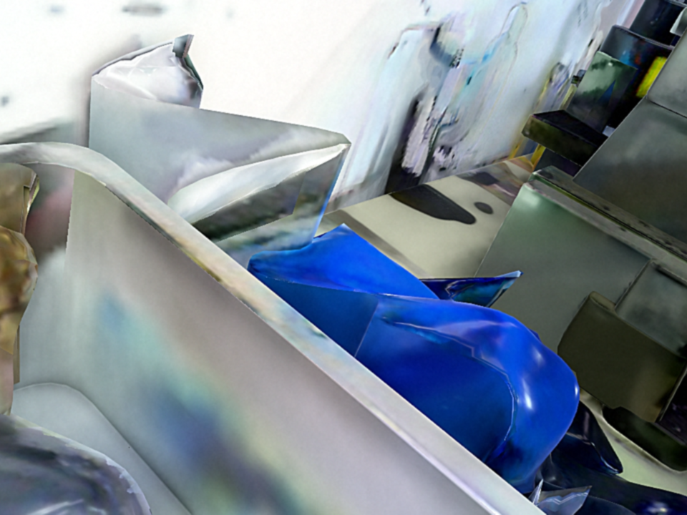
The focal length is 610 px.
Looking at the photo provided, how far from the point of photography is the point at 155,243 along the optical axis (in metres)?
0.285

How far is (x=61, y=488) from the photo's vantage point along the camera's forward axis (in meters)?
0.224

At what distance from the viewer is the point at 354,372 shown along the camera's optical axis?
0.245 metres

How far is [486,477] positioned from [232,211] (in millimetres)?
173

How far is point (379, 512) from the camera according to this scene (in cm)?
23.7

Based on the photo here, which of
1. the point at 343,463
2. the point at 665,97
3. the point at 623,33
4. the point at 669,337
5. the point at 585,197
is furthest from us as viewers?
the point at 623,33

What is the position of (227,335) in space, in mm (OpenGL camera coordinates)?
(-51, -34, -268)

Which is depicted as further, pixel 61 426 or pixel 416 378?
pixel 61 426

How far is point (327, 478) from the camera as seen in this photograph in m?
0.250

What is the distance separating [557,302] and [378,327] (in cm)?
27.6

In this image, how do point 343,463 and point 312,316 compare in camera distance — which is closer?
point 343,463

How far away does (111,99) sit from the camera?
13.15 inches

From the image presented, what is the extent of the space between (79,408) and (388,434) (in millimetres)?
202

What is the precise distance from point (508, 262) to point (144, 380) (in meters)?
0.310

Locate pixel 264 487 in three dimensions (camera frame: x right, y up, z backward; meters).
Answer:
(-0.036, -0.104, -0.274)

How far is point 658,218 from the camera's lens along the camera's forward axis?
0.481 meters

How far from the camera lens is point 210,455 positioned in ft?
0.959

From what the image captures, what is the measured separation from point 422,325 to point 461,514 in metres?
0.076

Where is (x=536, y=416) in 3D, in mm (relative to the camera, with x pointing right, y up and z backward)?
(84, -70, -267)

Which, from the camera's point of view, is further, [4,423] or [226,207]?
[226,207]

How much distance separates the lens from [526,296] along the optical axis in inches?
19.68

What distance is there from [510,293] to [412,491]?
30.9 centimetres

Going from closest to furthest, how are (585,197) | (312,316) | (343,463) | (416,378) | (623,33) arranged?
(343,463), (416,378), (312,316), (585,197), (623,33)
